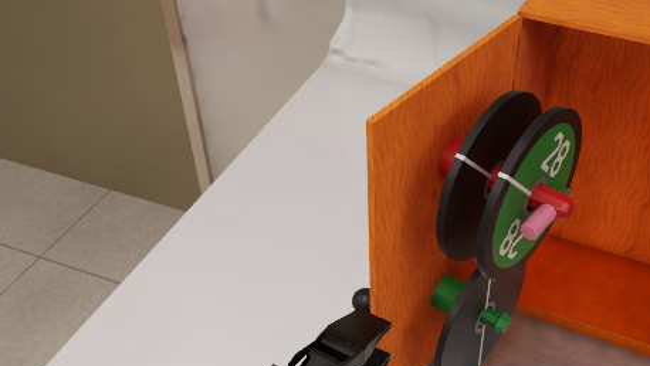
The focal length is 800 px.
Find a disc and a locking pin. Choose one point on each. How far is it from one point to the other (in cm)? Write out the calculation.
Disc: at (559, 134), depth ~ 58.3 cm
Locking pin: at (544, 213), depth ~ 57.6 cm
Gap across the image ~ 6.0 cm
Depth gap = 58.3 - 57.6 = 0.7 cm
Total distance = sqrt(gap across the image**2 + depth gap**2) = sqrt(6.0**2 + 0.7**2) = 6.0 cm
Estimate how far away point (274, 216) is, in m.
1.202
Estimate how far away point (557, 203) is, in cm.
58.2
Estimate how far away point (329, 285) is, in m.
1.096
